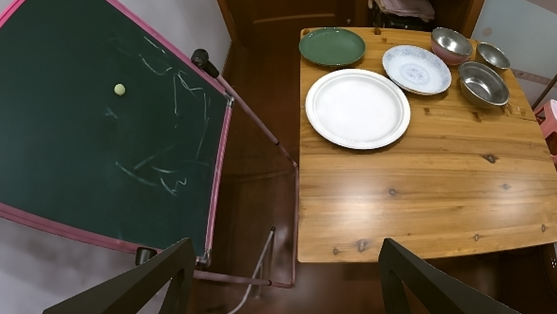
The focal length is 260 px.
Operator: The surface at (385, 171), relative to the gripper: left side or right side?
Robot: right
Operator: The surface at (16, 218), relative to the gripper: left side or right side?
Robot: left
Operator: The surface at (19, 217), relative to the gripper: left side or right side?
Robot: left
Operator: What is the projected distance from the fingertips to the surface at (385, 171) along the approach direction? Report lengths in inches. Number only.
Robot: 13.9
Operator: Does the TCP fall short of the surface at (19, 217) after 6.1 inches along its heading?
Robot: No.
Operator: Report the distance the surface at (16, 218) lies ahead of the fingertips along the gripper's heading. Report lengths in inches. Number only.
Robot: 3.5
